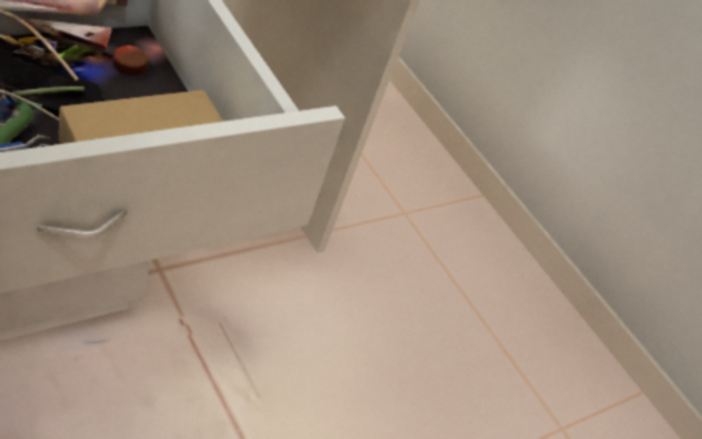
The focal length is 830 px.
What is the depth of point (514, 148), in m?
1.804
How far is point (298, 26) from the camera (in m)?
1.536
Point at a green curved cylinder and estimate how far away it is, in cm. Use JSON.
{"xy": [17, 126], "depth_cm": 80.5}
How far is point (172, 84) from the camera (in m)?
0.935
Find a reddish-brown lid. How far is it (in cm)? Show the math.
Position in the image: (133, 66)
Edges: (112, 60), (147, 60)
Apparent size = 147 - 112 = 35 px
Actual size: about 3.8 cm
Distance from the camera = focal length * actual size / apparent size = 830 * 3.8 / 35 = 90.1 cm
